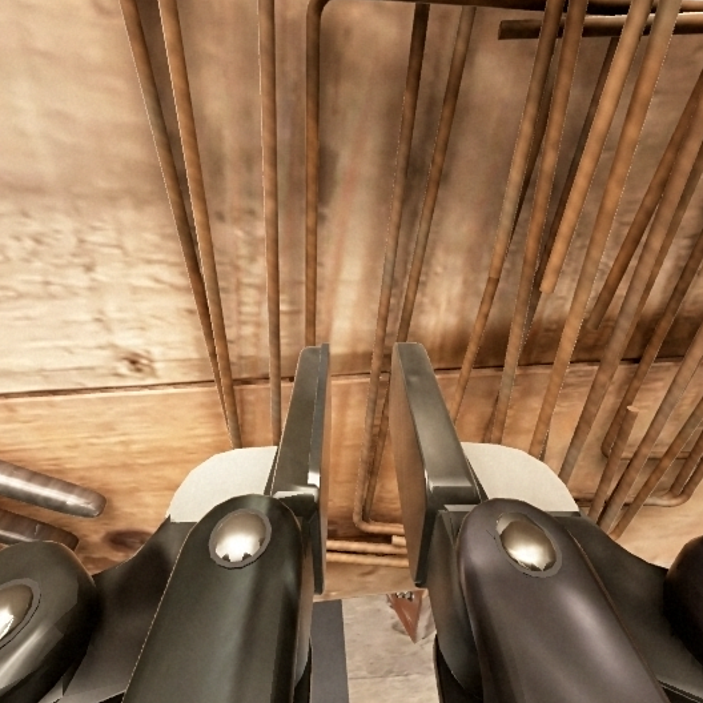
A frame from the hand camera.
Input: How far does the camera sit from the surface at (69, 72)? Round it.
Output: 8 cm
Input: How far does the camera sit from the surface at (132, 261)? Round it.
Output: 11 cm
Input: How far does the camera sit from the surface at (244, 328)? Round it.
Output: 12 cm
